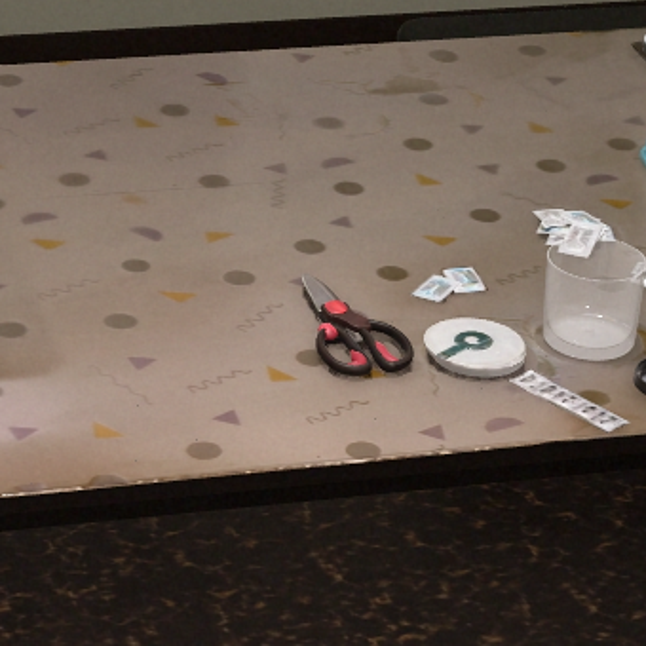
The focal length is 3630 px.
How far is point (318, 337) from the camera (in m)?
3.523
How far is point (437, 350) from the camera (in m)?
3.515
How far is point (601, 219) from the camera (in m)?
3.830
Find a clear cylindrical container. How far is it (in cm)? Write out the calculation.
Position in the image: (586, 282)
Endpoints: (545, 291), (639, 305)
Size in pixels = sqrt((639 - 545)^2 + (305 - 291)^2) = 95 px
Actual size ≈ 9.3 cm
Depth = focal length * actual size / size in pixels = 3630 * 9.3 / 95 = 355.4 cm
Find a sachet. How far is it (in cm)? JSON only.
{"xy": [436, 291], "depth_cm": 365.1}
